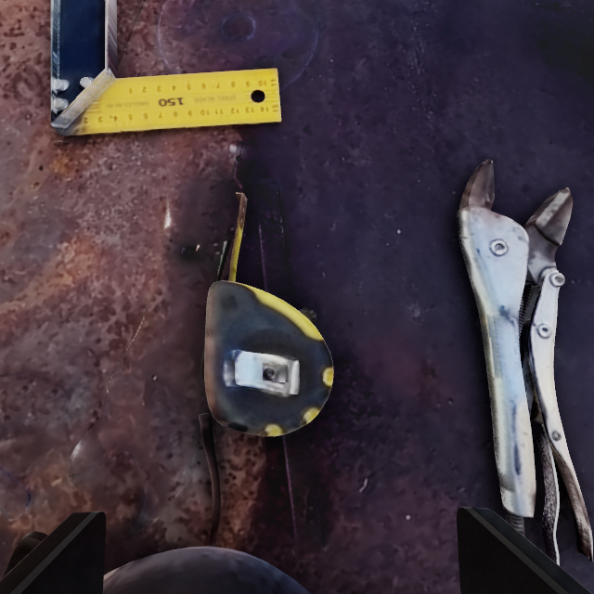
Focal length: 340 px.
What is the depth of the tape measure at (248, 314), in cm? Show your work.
Real size ≈ 5.8 cm
Opposite edges: (206, 314), (315, 314)
Size in pixels = 315 − 206 = 109 px
Depth = focal length × real size / size in pixels = 340 × 5.8 / 109 = 18.1 cm
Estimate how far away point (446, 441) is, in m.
0.20
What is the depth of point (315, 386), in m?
0.17
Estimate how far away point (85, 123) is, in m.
0.22
